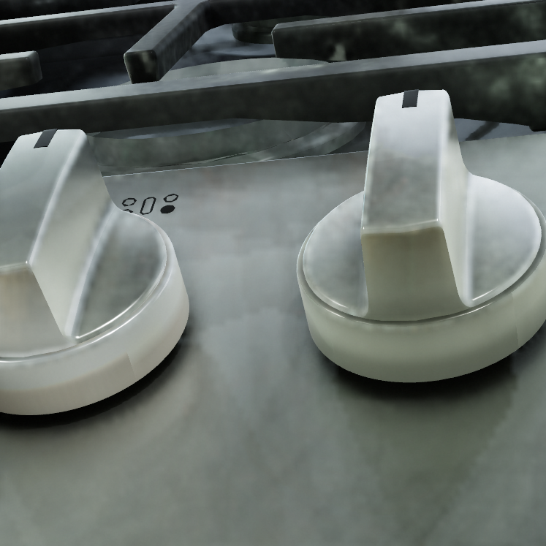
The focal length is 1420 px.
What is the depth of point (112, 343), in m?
0.279
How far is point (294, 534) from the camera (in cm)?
25.1
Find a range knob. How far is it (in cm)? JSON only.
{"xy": [430, 263], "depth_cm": 25.8}
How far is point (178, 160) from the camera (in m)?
0.456
